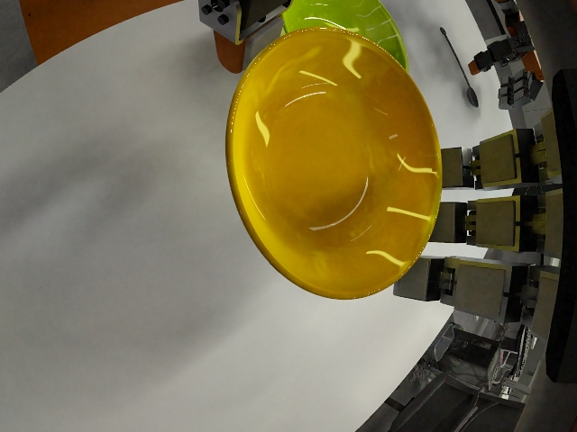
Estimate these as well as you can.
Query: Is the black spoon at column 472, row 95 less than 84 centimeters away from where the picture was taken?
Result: yes
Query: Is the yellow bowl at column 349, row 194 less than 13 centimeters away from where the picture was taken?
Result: no
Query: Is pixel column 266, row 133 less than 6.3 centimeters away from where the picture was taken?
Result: no
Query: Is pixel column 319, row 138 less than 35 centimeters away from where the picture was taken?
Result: yes
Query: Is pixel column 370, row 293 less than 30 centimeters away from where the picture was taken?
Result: yes
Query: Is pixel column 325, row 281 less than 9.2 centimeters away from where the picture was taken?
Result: no
